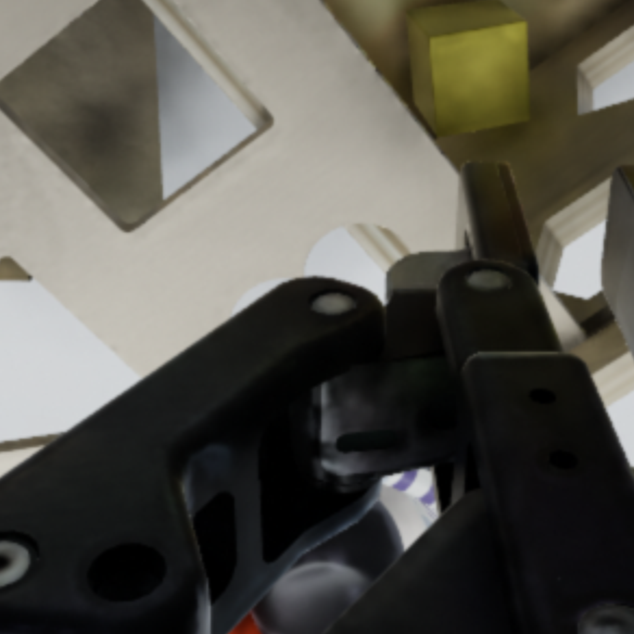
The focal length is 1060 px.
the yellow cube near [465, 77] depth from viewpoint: 28.1 centimetres
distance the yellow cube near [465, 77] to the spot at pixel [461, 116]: 1.1 centimetres
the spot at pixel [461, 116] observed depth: 28.7 centimetres
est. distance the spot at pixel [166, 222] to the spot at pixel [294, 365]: 9.3 centimetres
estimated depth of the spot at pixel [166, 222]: 19.4 centimetres
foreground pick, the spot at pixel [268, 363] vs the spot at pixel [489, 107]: the spot at pixel [268, 363]
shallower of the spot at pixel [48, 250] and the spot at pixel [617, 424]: the spot at pixel [48, 250]
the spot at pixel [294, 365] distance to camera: 10.8 centimetres
